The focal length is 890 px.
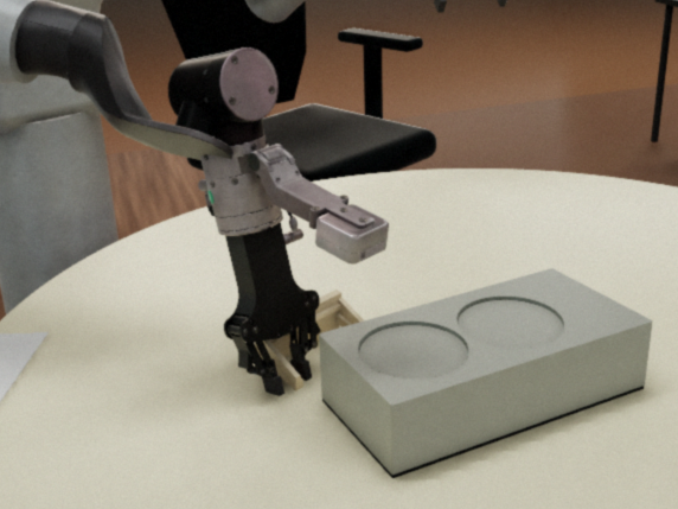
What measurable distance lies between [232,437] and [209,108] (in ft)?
0.88

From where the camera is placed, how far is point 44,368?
2.762 feet

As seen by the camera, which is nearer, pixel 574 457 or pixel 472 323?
pixel 574 457

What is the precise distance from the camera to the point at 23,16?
71.7 centimetres

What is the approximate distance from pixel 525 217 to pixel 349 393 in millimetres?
495

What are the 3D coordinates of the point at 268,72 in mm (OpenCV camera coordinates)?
(-57, -146, 713)

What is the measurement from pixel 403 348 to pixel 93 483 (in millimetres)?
266

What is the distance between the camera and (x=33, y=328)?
0.91 meters

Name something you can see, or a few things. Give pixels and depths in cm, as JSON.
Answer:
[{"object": "grey box", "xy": [509, 376], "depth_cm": 70.0}]

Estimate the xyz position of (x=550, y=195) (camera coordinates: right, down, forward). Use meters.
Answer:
(0.282, -0.079, 1.198)

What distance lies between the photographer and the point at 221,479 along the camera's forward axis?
68.9 cm

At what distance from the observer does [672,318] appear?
2.925 ft

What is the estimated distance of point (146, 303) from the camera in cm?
95.5

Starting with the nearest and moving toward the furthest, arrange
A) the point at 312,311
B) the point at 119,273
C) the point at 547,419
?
1. the point at 547,419
2. the point at 312,311
3. the point at 119,273

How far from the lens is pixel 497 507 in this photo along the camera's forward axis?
25.72 inches

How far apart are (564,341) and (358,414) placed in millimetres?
177

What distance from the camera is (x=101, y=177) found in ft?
3.88

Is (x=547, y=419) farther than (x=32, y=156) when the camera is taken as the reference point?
No
